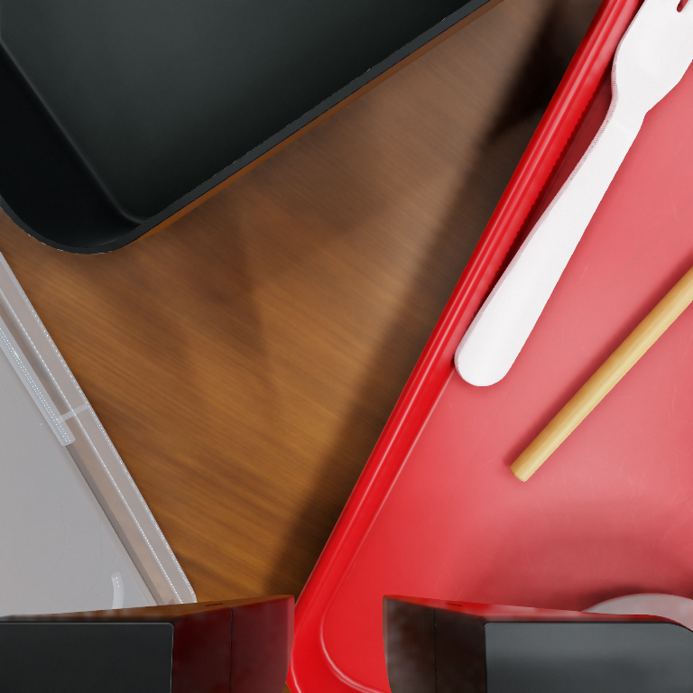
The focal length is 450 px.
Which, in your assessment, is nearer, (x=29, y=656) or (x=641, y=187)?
(x=29, y=656)

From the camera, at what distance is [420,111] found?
15.6 centimetres

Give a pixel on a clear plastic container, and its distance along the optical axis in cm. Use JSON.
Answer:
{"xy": [92, 455], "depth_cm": 18.4}

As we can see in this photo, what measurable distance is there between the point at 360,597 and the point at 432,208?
165mm

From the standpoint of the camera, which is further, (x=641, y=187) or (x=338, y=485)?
(x=338, y=485)

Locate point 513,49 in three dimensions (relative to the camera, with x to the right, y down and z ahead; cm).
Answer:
(5.6, -9.9, 15.2)

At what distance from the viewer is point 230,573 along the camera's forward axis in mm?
201

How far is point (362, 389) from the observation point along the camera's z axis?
180mm

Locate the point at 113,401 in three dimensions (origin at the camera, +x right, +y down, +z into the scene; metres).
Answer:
(-0.094, 0.022, 0.182)

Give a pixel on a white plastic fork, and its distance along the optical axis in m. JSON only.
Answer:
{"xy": [550, 244], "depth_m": 0.155}

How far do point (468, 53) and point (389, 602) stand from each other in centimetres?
16.7

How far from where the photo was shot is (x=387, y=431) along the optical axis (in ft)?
0.539

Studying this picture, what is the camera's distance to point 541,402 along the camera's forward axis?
17.8 centimetres

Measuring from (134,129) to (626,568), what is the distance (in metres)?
0.260

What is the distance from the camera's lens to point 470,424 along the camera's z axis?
0.589ft

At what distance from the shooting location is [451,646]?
0.218 feet

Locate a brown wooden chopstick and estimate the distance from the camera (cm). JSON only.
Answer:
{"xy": [616, 365], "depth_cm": 16.7}

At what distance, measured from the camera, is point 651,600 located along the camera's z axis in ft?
0.606

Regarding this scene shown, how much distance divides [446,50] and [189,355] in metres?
0.142

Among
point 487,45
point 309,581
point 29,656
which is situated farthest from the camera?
point 309,581
